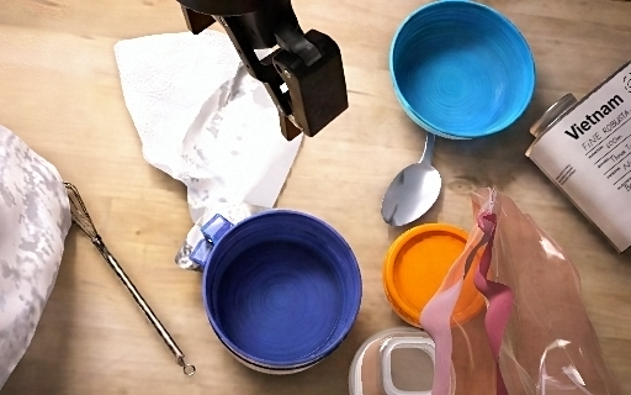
- From the camera's point of view, is the light blue bowl @ (452,93) or the point at (353,262) farther away? Answer in a sentence.
- The light blue bowl @ (452,93) is further.
- what depth is the spoon @ (407,189) at
Tell me briefly.
- Maybe 32.0 inches.
- Estimate depth: the metal whisk @ (130,288). Tell me briefly.
- 30.2 inches or so.
- Range to the point at (321,159)? Tell me briefly.
- Around 32.3 inches.
